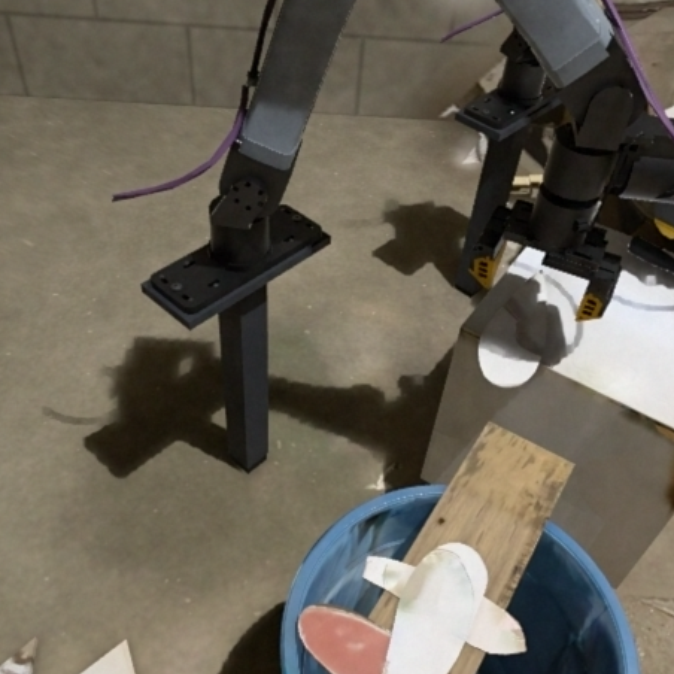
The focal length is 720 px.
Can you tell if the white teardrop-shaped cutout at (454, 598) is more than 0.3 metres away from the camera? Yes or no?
Yes.
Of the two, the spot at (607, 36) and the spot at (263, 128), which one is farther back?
The spot at (263, 128).
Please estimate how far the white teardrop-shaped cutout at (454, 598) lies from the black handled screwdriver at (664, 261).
0.549 metres.
